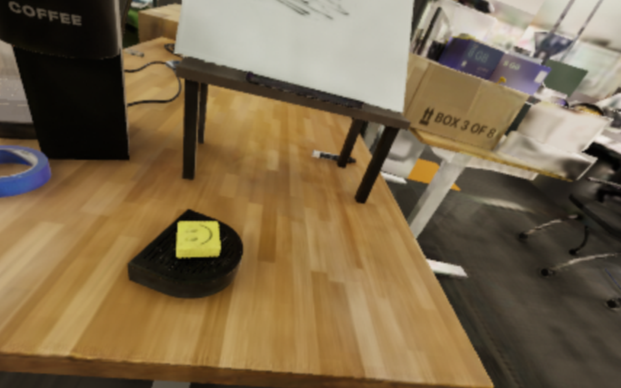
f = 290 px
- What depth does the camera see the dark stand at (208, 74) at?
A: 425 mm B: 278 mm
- A: 425 mm
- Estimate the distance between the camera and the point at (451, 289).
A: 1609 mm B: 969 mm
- A: 1609 mm
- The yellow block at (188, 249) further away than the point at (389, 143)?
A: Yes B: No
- B: No
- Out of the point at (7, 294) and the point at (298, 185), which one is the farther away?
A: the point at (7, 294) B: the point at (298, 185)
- B: the point at (298, 185)
